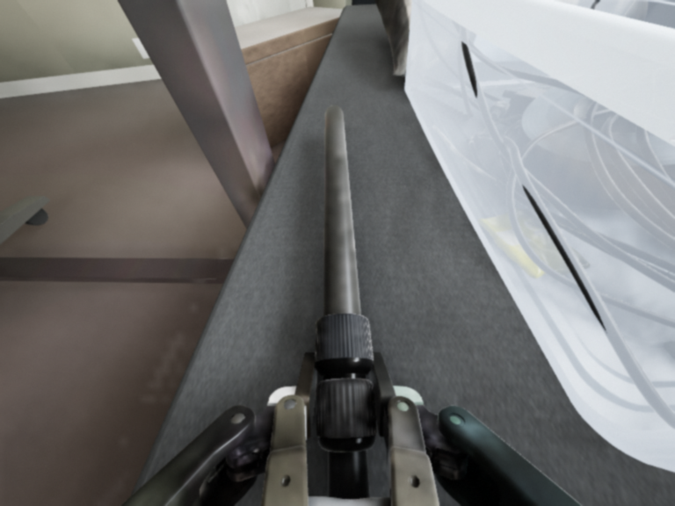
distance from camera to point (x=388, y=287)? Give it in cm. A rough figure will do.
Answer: 19 cm, roughly.
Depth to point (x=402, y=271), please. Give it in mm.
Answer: It's 193 mm away.
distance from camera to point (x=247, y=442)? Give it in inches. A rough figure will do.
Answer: Its depth is about 3 in.
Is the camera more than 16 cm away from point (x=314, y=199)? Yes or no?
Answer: yes
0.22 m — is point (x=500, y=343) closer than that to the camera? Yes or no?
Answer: yes
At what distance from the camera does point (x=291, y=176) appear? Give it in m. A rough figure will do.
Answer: Depth: 0.28 m.
